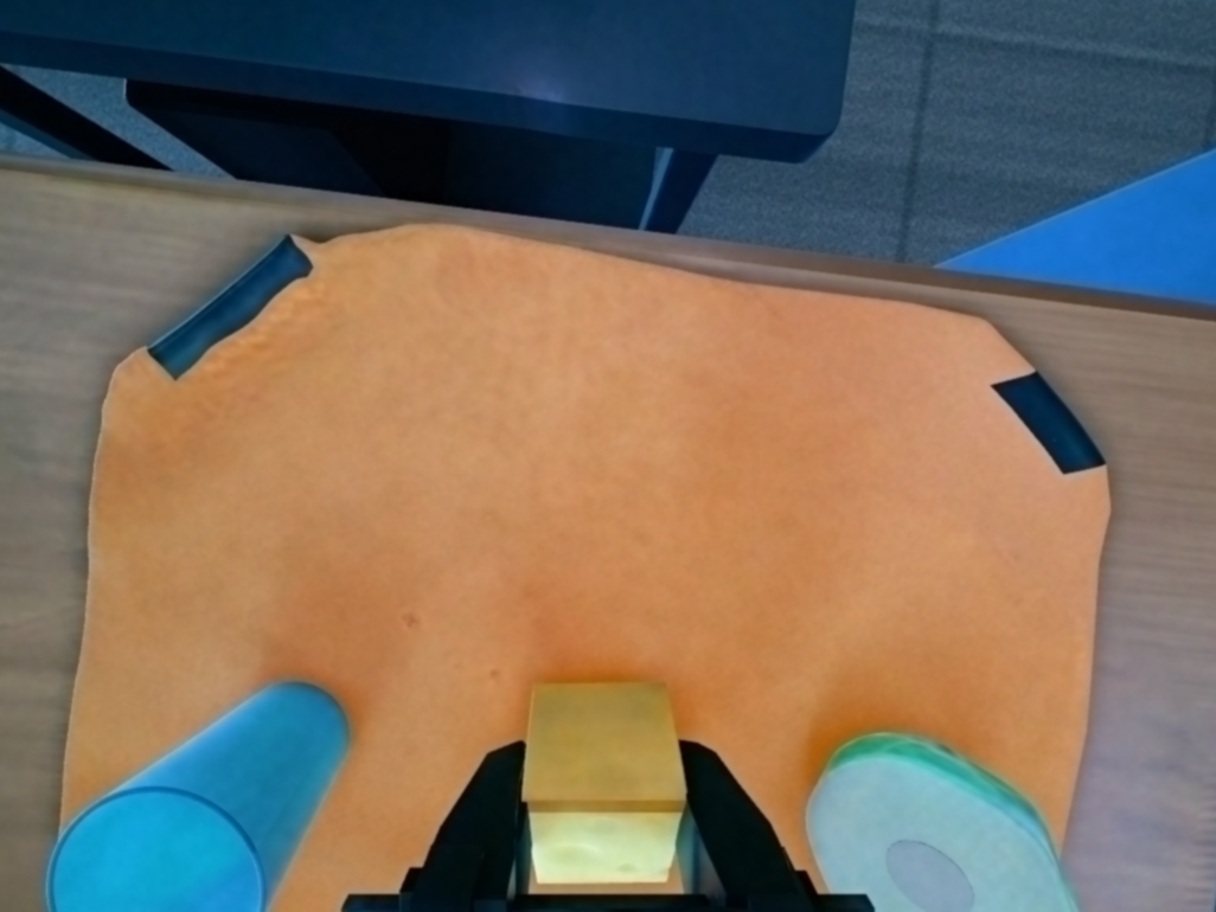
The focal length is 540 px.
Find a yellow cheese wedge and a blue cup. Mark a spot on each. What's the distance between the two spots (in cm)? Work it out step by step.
Yellow cheese wedge: at (613, 801), depth ≈ 11.8 cm
Blue cup: at (170, 827), depth ≈ 13.0 cm
Gap across the image ≈ 10.7 cm
Depth gap = 13.0 - 11.8 = 1.2 cm
Straight-line distance = √(gap across the image² + depth gap²) = √(10.7² + 1.2²) = 10.8 cm
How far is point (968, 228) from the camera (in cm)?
92.3
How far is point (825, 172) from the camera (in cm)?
91.5
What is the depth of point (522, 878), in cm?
10.9
